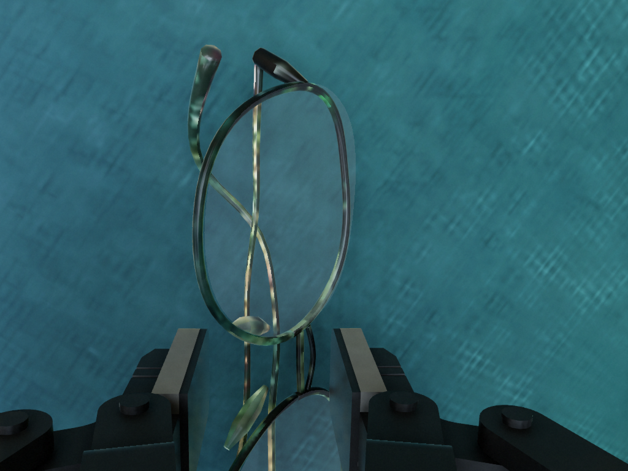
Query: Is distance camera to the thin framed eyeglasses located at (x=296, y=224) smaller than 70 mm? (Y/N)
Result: N
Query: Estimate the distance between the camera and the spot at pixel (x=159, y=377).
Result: 124 mm
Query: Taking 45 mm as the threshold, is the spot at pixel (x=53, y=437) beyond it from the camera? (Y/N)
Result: Y
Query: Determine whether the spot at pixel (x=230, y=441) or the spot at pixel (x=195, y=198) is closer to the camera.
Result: the spot at pixel (x=195, y=198)
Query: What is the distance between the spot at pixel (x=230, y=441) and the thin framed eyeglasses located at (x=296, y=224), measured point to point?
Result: 50 mm
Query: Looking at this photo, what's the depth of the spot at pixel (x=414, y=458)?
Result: 88 mm
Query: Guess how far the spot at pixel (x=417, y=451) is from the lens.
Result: 90 mm
